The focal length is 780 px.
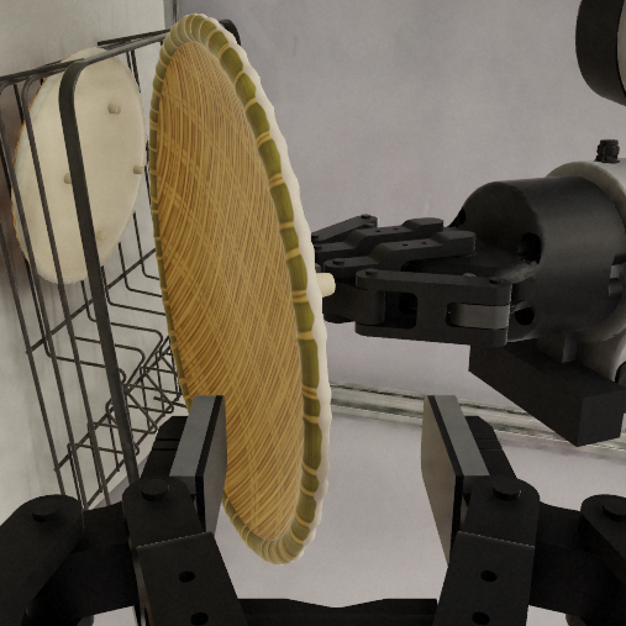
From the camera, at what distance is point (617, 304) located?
35.5 centimetres

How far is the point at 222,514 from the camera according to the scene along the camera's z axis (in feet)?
2.487

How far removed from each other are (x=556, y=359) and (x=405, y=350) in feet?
1.757

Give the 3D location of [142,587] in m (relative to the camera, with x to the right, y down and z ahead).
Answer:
(-0.026, 0.041, 0.118)

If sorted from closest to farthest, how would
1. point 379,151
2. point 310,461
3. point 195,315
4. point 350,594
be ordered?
1. point 310,461
2. point 195,315
3. point 350,594
4. point 379,151

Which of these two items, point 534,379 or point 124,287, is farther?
point 124,287

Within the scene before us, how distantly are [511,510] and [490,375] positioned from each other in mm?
284

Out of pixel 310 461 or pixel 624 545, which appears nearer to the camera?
pixel 624 545

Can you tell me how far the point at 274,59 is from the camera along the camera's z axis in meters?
0.858

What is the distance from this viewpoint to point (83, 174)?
1.531 ft

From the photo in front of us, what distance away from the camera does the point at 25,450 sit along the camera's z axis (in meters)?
0.631

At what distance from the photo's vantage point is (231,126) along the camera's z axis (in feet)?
0.818

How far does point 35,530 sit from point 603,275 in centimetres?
27.7

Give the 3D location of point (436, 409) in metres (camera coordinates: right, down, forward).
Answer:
(0.028, 0.022, 0.176)

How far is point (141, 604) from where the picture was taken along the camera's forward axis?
12.5 cm

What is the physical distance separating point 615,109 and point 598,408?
50.5 centimetres

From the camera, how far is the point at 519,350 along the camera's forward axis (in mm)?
401
